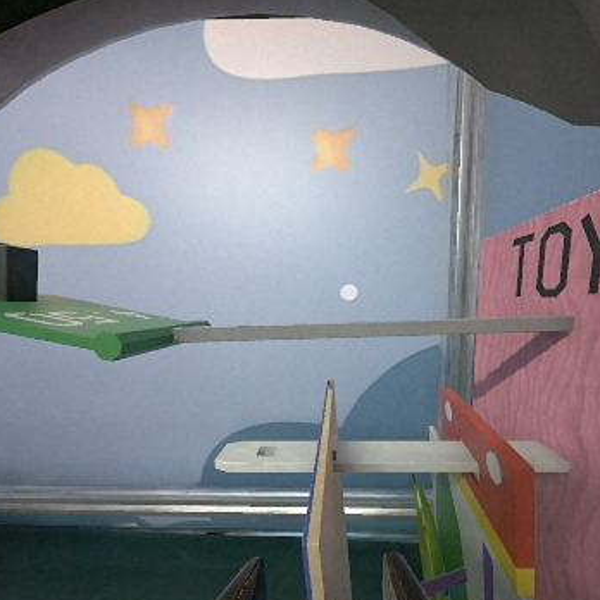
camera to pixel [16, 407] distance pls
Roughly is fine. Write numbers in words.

fifty-two centimetres

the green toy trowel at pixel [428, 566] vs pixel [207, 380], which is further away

pixel [207, 380]

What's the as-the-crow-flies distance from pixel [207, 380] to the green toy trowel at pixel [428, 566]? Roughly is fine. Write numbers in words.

thirty-nine centimetres

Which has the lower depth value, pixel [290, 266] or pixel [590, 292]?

pixel [590, 292]

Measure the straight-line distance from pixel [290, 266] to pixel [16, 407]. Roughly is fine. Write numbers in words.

fifty-three centimetres

